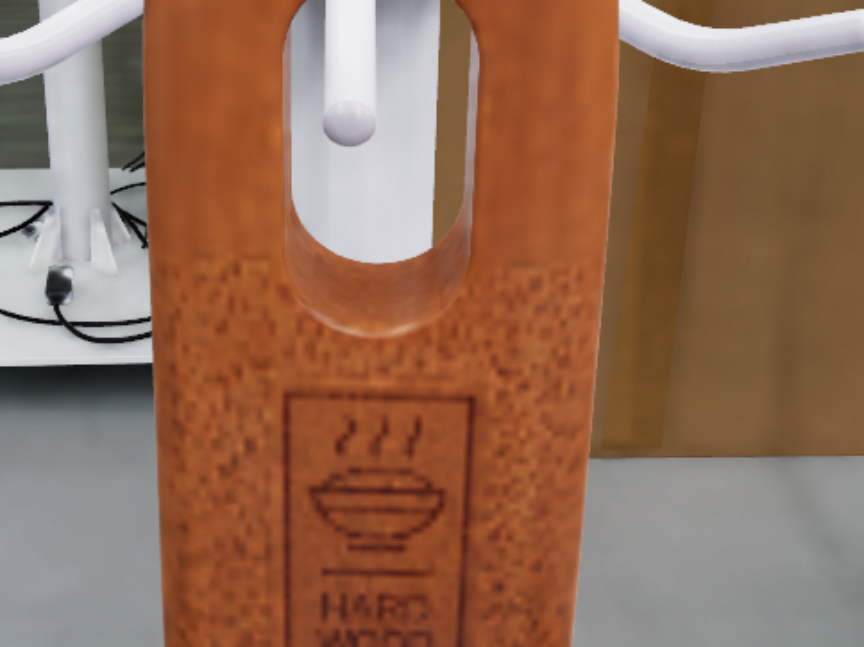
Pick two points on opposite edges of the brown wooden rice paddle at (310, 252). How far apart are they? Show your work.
True size ≈ 2.5 cm
Opposite edges: (148, 252), (605, 252)
Size in the image = 605 - 148 = 457 px
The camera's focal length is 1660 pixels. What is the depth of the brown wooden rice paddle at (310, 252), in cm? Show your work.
Depth = focal length × true size / size in the image = 1660 × 2.5 / 457 = 9.1 cm
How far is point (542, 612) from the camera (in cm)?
9.8
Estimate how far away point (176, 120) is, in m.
0.085
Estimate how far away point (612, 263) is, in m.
2.038
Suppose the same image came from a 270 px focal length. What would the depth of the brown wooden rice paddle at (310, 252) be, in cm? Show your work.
Depth = focal length × true size / size in the image = 270 × 2.5 / 457 = 1.5 cm
